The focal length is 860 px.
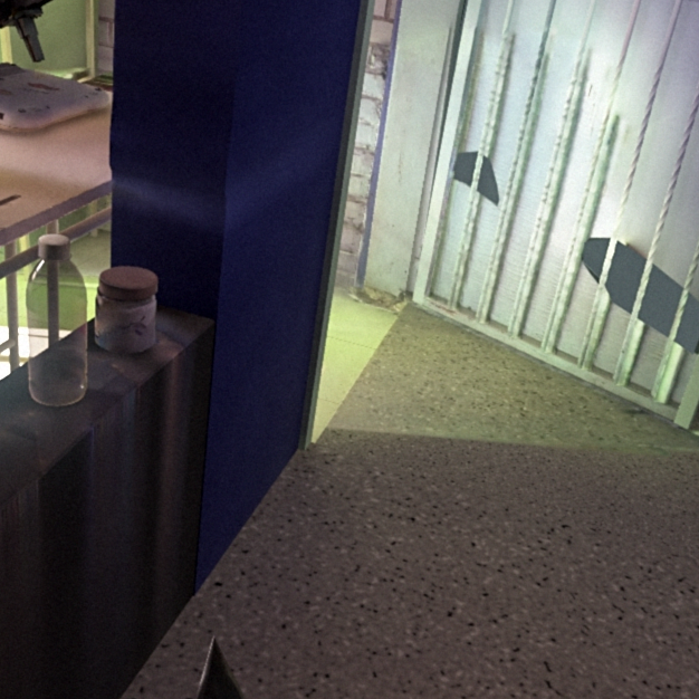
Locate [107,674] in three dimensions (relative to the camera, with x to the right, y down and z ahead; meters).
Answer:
(-0.324, 0.437, 1.168)

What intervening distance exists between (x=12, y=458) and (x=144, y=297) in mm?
268

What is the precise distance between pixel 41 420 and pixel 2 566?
6.51 inches

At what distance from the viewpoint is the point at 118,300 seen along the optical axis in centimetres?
104.9

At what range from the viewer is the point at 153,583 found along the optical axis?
124.2 centimetres

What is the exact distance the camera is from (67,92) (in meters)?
1.425

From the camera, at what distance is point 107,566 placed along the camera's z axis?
42.29 inches

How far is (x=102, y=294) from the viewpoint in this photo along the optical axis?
3.474 feet

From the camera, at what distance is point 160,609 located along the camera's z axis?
1298 mm

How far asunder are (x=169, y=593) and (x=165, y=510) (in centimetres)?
17.9

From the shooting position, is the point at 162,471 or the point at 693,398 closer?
the point at 162,471

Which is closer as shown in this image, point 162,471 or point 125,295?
point 125,295

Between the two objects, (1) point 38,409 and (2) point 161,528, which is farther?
(2) point 161,528

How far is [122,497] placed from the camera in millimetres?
1062

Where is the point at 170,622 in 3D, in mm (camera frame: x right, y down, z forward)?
(-280, 427, 1358)

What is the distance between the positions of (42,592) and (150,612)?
0.366 meters

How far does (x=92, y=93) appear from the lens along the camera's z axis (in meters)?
1.452

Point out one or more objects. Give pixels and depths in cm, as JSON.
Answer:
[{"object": "round lidded container", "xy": [120, 317], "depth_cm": 105.5}, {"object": "clear bottle", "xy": [58, 350], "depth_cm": 92.3}, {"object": "white laptop", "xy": [37, 98], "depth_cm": 135.7}]
